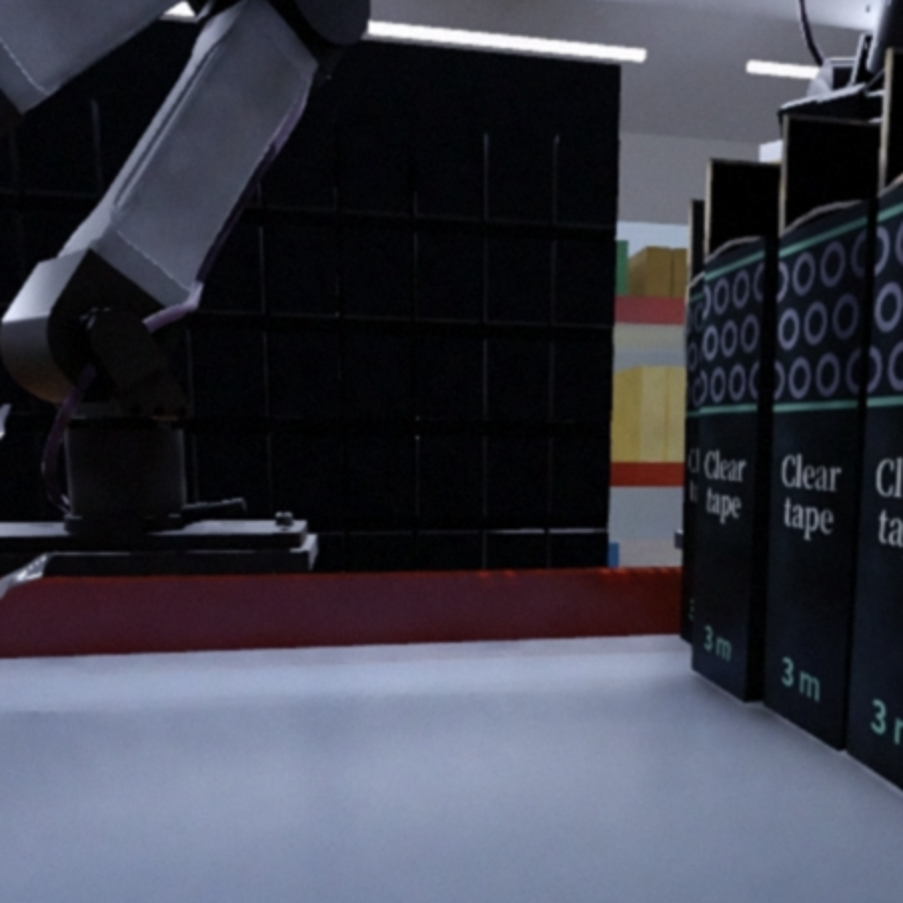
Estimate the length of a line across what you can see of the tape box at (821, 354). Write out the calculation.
Physical span ≈ 15.1 cm
Endpoints: (806, 730), (832, 118)
Span in pixels = √((832 - 806)² + (730 - 118)²) = 613 px
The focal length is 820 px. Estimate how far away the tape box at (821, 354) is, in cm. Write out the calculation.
Distance = focal length × physical span / span in pixels = 820 × 15.1 / 613 = 20.2 cm
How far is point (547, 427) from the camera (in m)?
1.60
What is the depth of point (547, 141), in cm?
148.3
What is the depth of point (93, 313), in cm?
42.2
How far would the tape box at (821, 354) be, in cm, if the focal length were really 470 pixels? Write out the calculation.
Distance = focal length × physical span / span in pixels = 470 × 15.1 / 613 = 11.6 cm
